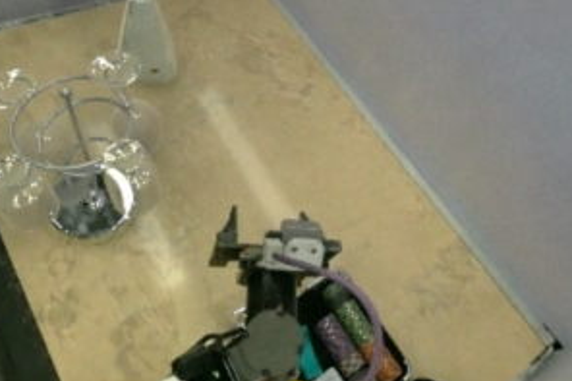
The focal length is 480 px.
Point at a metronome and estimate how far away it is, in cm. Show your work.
Position in the image: (155, 62)
Opposite edges: (131, 37), (170, 32)
Apparent span = √((170 - 131)² + (37 - 32)²) = 39 px
True span ≈ 7.6 cm
Distance from the camera = focal length × true span / apparent span = 480 × 7.6 / 39 = 93.5 cm
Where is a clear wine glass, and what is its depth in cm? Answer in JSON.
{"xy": [130, 157], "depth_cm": 63.6}
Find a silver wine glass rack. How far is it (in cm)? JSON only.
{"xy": [87, 192], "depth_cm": 78.8}
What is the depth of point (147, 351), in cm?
73.0
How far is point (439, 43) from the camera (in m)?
0.864
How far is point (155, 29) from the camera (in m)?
0.892
